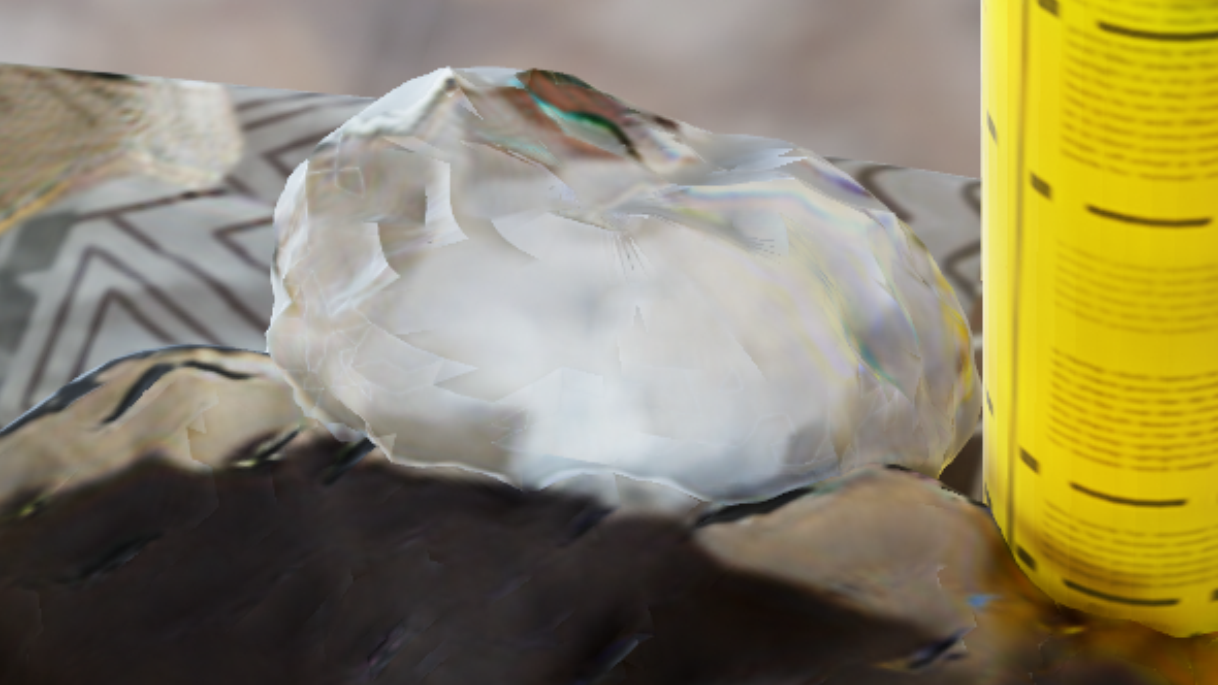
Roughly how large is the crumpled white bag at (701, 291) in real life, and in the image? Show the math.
Physical size ≈ 12.9 cm
Endpoints: (272, 261), (963, 310)
Size in pixels = √((963 - 272)² + (310 - 261)²) = 693 px
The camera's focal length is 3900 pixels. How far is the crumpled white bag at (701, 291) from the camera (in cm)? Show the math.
Distance = focal length × physical size / size in pixels = 3900 × 12.9 / 693 = 72.6 cm
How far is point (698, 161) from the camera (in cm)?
71.7
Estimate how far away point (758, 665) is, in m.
0.673
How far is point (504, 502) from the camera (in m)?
0.702
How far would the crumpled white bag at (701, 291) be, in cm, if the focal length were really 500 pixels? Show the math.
Distance = focal length × physical size / size in pixels = 500 × 12.9 / 693 = 9.3 cm
